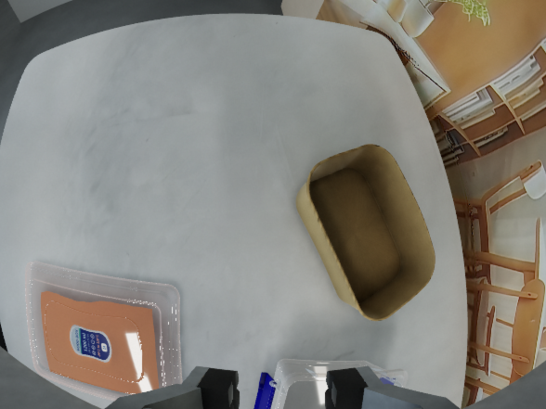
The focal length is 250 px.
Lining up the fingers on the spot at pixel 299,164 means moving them 2.0 centimeters to the right and 14.9 centimeters up.
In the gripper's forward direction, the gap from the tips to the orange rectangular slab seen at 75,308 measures 10.9 centimeters.
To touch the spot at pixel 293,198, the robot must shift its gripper 1.3 centimeters to the right, 10.9 centimeters up and 17.9 centimeters forward.
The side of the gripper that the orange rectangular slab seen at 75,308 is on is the left.
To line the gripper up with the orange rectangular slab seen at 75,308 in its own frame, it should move 21.3 centimeters to the left and 2.0 centimeters down.
